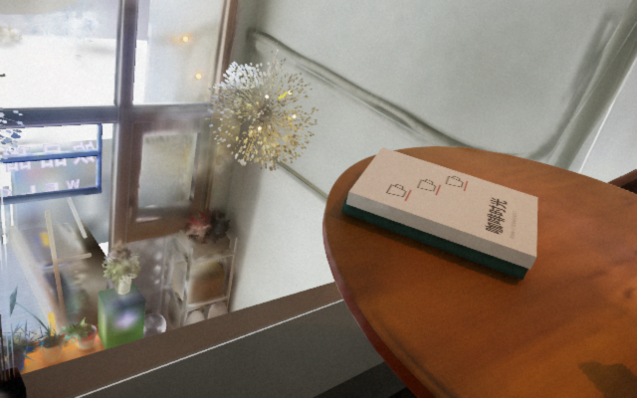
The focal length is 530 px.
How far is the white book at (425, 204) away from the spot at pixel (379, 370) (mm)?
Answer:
~763 millimetres
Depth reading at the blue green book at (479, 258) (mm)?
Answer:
~580 millimetres
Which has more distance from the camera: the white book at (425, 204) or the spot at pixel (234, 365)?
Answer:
the spot at pixel (234, 365)
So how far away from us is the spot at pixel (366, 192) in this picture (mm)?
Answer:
~602 millimetres
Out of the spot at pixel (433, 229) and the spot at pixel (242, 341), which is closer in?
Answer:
the spot at pixel (433, 229)
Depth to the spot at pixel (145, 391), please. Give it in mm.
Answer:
~1028 millimetres
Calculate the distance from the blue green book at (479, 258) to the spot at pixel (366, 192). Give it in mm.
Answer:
~143 millimetres
